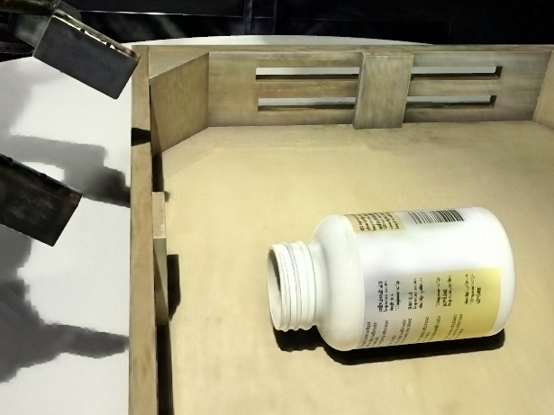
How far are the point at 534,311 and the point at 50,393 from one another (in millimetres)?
213

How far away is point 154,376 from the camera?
0.269 metres

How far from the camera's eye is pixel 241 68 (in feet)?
1.492

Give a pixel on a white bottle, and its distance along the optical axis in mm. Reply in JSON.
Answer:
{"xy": [338, 284], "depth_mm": 315}

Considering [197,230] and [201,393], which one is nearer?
[201,393]

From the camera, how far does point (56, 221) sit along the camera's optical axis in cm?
26.4

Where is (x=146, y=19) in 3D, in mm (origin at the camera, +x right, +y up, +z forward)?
(-106, 154, 670)

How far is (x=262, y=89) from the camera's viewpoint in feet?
1.525

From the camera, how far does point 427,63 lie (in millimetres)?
468

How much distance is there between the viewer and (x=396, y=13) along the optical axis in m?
0.711

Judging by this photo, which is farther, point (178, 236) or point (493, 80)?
point (493, 80)

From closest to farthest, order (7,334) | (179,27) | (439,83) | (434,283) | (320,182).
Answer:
(434,283) → (7,334) → (320,182) → (439,83) → (179,27)

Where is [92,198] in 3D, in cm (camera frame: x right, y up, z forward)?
(-9.4, 0.5, 42.2)

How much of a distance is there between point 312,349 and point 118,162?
0.543 feet

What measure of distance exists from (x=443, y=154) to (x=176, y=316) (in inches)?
7.66

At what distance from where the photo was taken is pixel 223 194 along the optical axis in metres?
0.427

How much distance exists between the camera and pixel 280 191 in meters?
0.432
